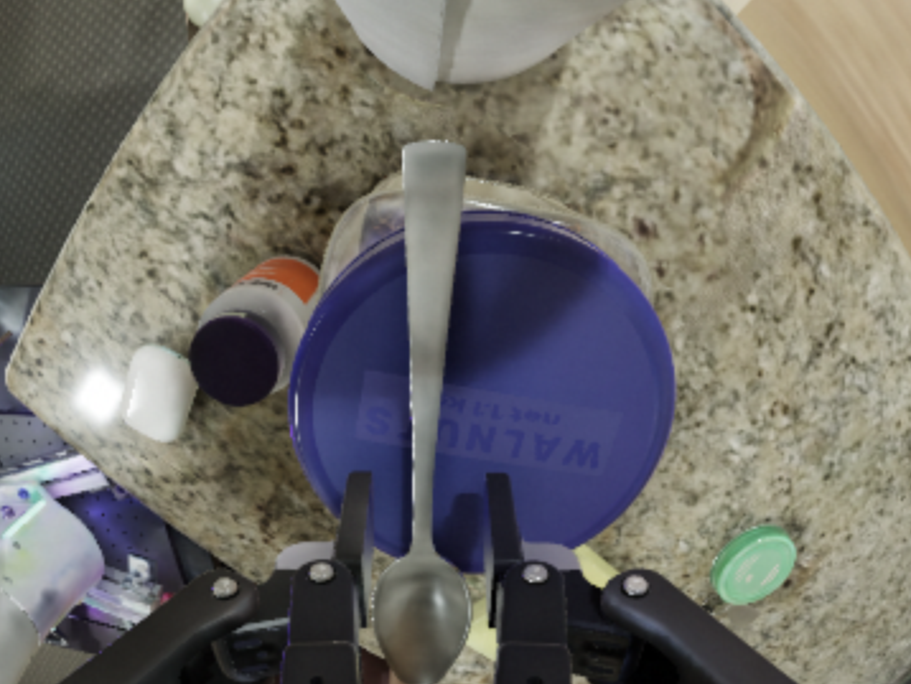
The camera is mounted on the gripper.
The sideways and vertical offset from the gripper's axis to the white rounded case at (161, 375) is 158mm left and 36mm down.
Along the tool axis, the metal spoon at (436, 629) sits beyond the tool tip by 10mm.
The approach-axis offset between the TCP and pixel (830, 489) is 188mm.
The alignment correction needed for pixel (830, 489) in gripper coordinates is 311mm right and 145mm down.
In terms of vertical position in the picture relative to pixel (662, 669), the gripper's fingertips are further up.
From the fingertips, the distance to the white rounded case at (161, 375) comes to 235mm.
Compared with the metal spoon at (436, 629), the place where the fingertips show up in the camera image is higher.
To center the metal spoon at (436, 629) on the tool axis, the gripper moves 2mm right and 60mm down.
